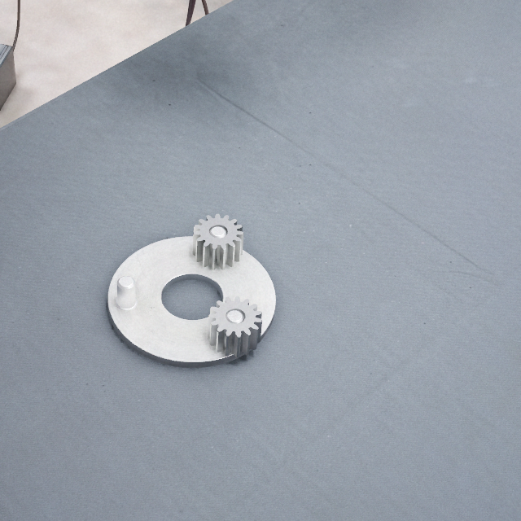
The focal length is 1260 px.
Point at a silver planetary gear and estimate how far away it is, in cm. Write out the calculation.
Position in the image: (208, 255)
Endpoints: (217, 266), (219, 214)
Size in pixels = √((219 - 217)² + (266 - 214)²) = 52 px
Real size ≈ 4.3 cm
Distance from the camera = focal length × real size / size in pixels = 1260 × 4.3 / 52 = 104.2 cm
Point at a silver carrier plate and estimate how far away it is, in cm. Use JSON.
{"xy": [181, 344], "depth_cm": 99.3}
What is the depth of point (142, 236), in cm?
108.4
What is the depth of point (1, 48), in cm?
253.6
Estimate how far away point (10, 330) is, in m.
1.004
